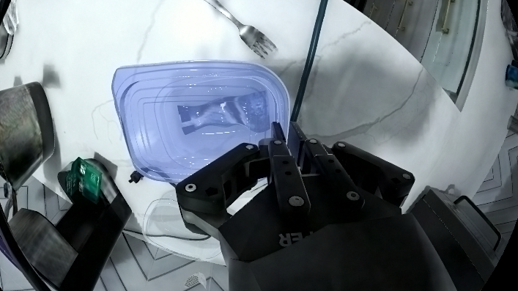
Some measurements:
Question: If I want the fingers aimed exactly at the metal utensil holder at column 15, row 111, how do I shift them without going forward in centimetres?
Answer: 43.3 cm to the left, 1.8 cm up

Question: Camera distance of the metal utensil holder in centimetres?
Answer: 19.0 cm

